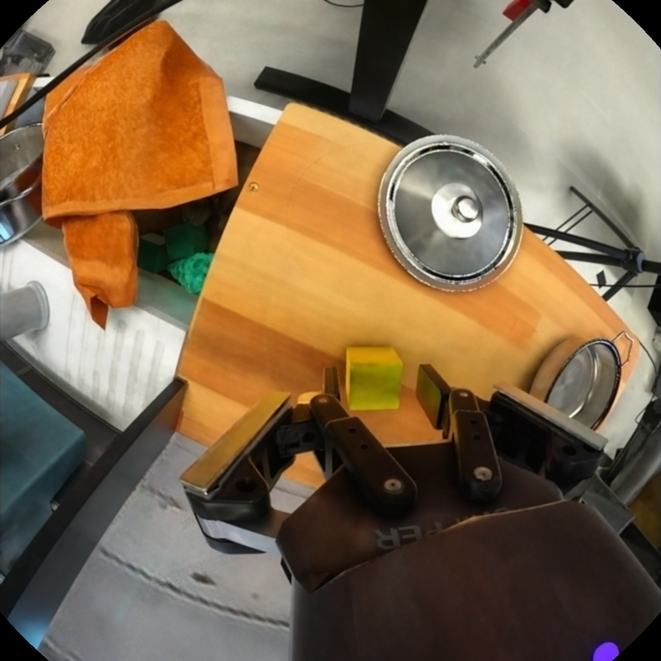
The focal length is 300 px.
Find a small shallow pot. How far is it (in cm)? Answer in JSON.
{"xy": [563, 376], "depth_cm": 19.6}
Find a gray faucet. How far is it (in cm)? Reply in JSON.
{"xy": [18, 311], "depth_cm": 14.2}
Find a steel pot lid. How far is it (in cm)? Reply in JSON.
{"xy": [446, 219], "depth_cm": 16.2}
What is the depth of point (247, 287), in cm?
17.7
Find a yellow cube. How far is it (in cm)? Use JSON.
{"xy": [378, 365], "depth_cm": 15.9}
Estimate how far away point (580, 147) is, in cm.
62.3
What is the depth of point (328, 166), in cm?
15.9
